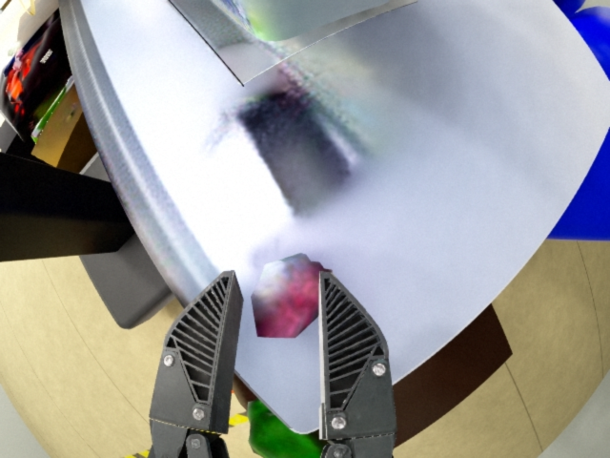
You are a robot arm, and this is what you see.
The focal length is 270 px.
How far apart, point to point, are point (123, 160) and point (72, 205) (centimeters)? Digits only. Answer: 43.7
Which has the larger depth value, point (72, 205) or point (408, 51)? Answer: point (72, 205)
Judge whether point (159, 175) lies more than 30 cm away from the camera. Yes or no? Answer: No.
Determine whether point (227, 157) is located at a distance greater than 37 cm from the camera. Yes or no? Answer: No.
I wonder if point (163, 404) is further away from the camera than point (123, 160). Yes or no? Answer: No.
